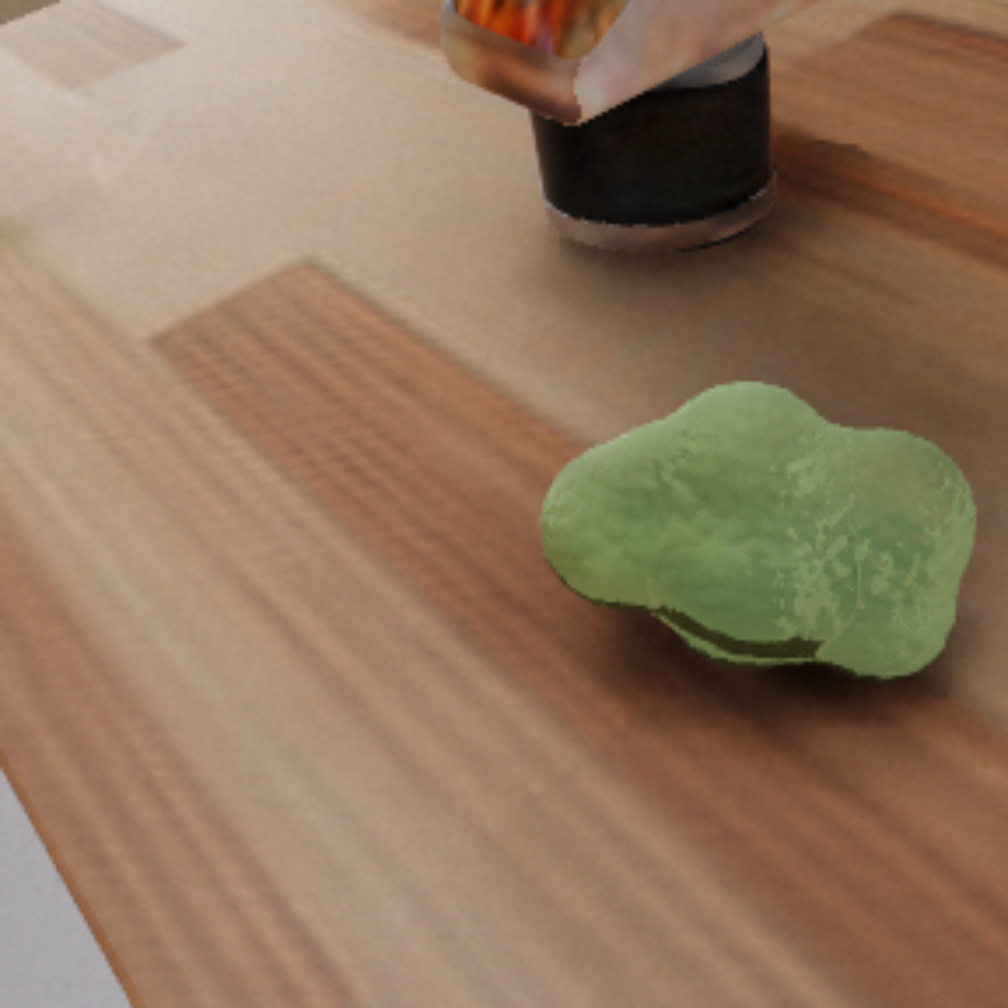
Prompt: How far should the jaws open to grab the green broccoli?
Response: A grasp on the green broccoli requires a jaw opening of about 2.6 cm.

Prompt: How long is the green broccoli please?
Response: The estimate for the length of the green broccoli is 3.8 cm.

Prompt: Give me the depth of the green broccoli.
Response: The estimated depth of the green broccoli from the camera is 10.7 cm.

